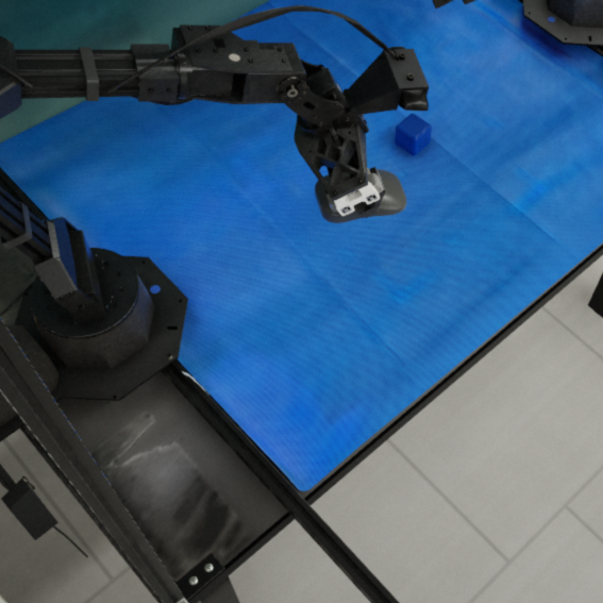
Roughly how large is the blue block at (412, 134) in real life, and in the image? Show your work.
Actual size ≈ 5.3 cm
Opposite edges: (403, 149), (423, 119)
Apparent size = √((423 - 403)² + (149 - 119)²) = 36 px
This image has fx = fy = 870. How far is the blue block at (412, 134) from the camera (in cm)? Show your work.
Distance = focal length × actual size / apparent size = 870 × 5.3 / 36 = 128.1 cm
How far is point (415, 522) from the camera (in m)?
1.76
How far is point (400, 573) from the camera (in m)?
1.71
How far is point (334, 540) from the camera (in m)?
0.98
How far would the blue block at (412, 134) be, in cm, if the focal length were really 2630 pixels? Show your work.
Distance = focal length × actual size / apparent size = 2630 × 5.3 / 36 = 387.2 cm
